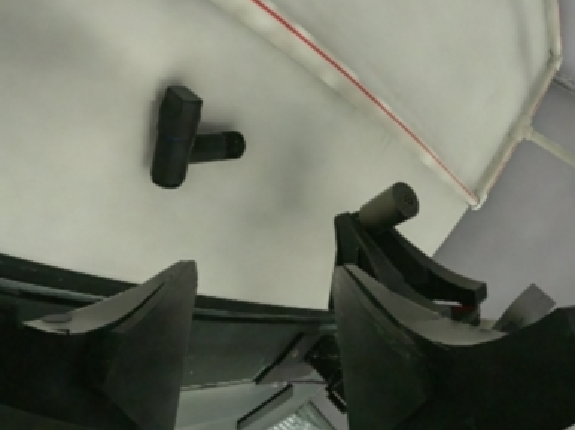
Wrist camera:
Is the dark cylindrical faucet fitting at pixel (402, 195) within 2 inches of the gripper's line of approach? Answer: No.
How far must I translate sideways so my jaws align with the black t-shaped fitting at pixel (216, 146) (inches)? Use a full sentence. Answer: I need to move sideways to line up with the black t-shaped fitting at pixel (216, 146), and the move is 1.4 inches left.
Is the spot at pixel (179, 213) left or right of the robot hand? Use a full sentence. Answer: In this image, the spot at pixel (179, 213) sits on the gripper's left.
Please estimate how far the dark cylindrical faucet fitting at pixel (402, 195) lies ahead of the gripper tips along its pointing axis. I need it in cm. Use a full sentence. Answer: For the fingertips to be even with the dark cylindrical faucet fitting at pixel (402, 195), the arm must advance 11.3 centimetres.
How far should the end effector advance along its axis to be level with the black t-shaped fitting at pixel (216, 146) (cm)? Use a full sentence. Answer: The black t-shaped fitting at pixel (216, 146) lies ahead of the gripper tips, along the gripper axis, by 11.9 centimetres.
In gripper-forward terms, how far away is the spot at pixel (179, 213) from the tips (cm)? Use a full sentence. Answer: The approach-axis offset between the TCP and the spot at pixel (179, 213) is 11.4 centimetres.
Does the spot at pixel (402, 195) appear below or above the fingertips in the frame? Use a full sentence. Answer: The spot at pixel (402, 195) appears above the fingertips in the frame.
